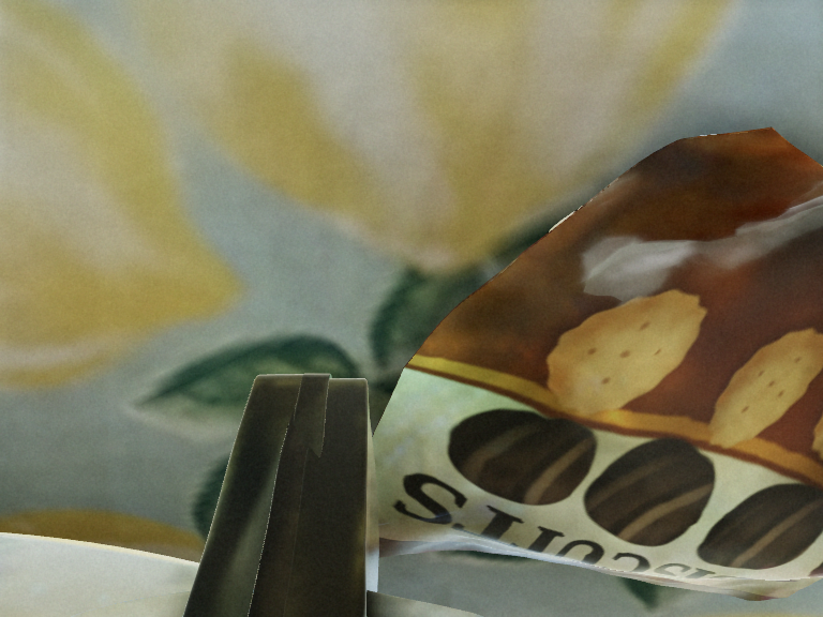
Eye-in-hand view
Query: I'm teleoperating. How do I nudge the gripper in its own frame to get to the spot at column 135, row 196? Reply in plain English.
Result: Using the gripper's own axes, the move from the fingertips to the spot at column 135, row 196 is 1.1 inches to the left, 0.4 inches up and 1.5 inches forward.
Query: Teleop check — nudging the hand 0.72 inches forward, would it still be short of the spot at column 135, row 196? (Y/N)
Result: Y
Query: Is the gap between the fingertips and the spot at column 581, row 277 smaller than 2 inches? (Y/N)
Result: Y
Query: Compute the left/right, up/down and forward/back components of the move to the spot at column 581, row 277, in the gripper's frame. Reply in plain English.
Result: In gripper coordinates, the offset from the fingertips to the spot at column 581, row 277 is 1.0 inches to the right, 0.4 inches up and 0.5 inches forward.
